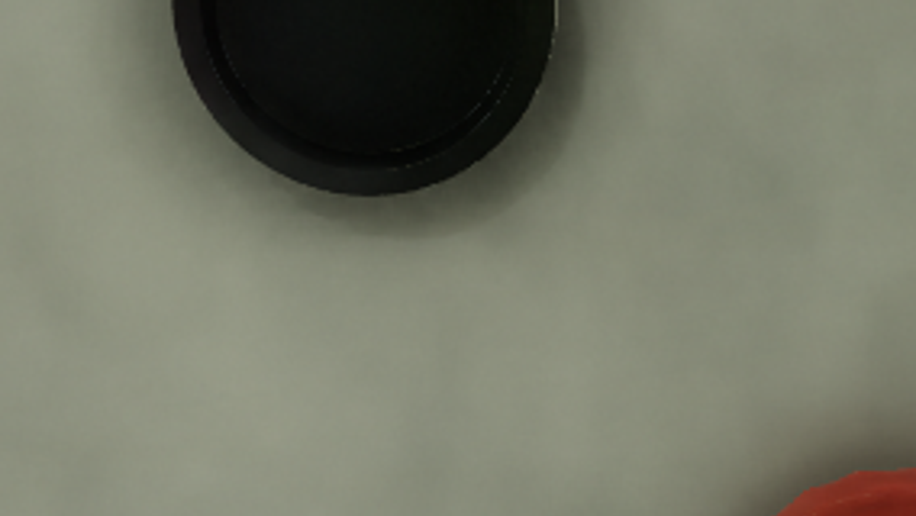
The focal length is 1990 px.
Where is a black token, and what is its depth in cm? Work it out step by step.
Pixel: (359, 53)
Endpoints: (171, 0), (557, 0)
Span in the image = 557 - 171 = 386 px
Real span ~ 3.2 cm
Depth = focal length * real span / span in the image = 1990 * 3.2 / 386 = 16.5 cm
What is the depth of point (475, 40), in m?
0.17
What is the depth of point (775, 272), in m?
0.18
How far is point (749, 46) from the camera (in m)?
0.17
